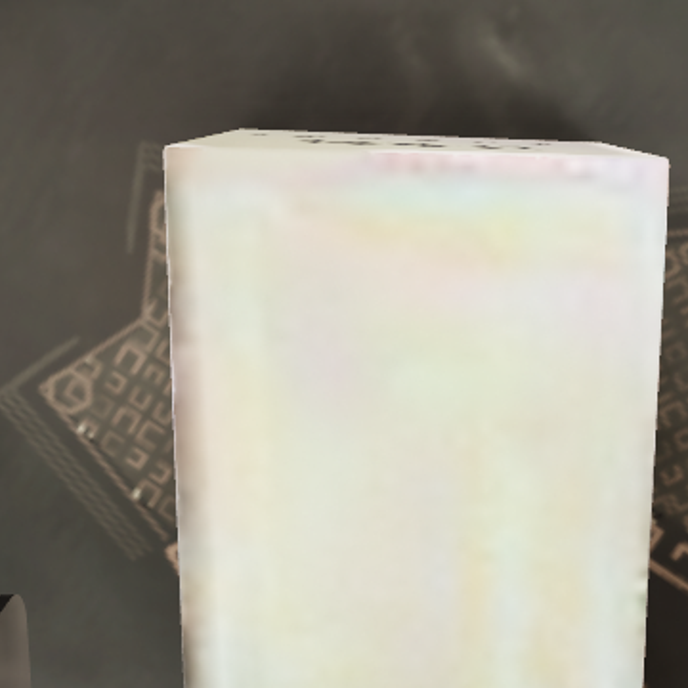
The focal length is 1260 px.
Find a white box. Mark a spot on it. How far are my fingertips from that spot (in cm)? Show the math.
Where the fingertips would meet: at (395, 647), depth ≈ 15.3 cm
White box: at (486, 432), depth ≈ 15.3 cm
Forward = object depth - fingertip depth = 15.3 - 15.3 = 0.0 cm
Right of the fingertips ≈ 1.1 cm
Down from the fingertips ≈ -2.6 cm
Distance = √(forward² + right² + down²) = √(0.0² + 1.1² + (-2.6)²) = 2.8 cm
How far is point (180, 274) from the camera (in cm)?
14.9
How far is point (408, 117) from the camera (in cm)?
20.4
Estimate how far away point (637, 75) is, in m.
0.203
